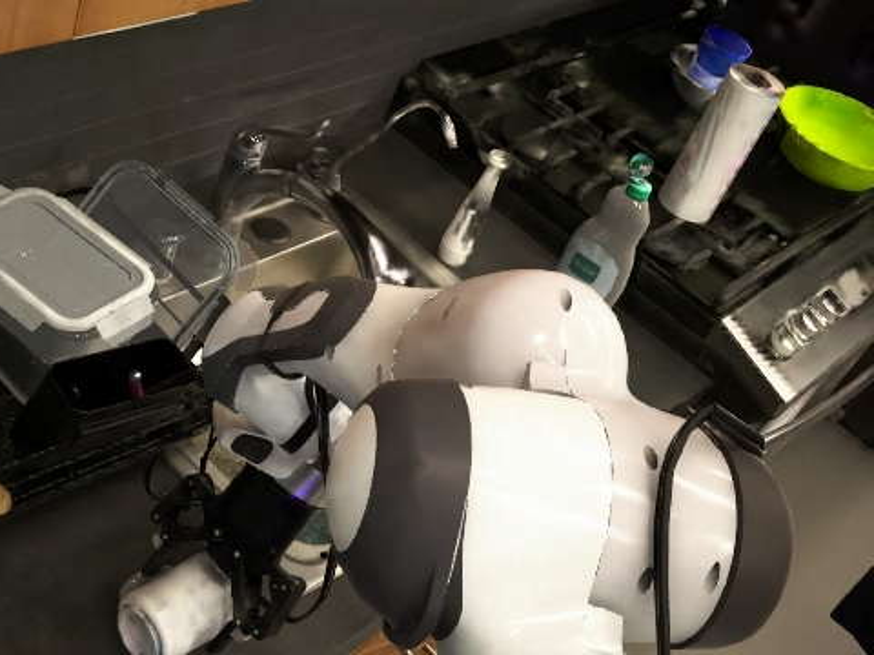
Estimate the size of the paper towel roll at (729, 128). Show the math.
True span: about 22.0 cm
Endpoints: (679, 217), (762, 71)
Apparent span = sqrt((762 - 679)^2 + (217 - 71)^2) = 168 px
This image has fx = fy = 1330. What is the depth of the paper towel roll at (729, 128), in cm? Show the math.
Depth = focal length * true span / apparent span = 1330 * 22.0 / 168 = 174.2 cm
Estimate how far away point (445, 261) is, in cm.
176.5
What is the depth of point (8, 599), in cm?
118.1
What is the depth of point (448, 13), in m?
1.93
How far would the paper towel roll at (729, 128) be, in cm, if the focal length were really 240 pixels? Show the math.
Depth = focal length * true span / apparent span = 240 * 22.0 / 168 = 31.4 cm
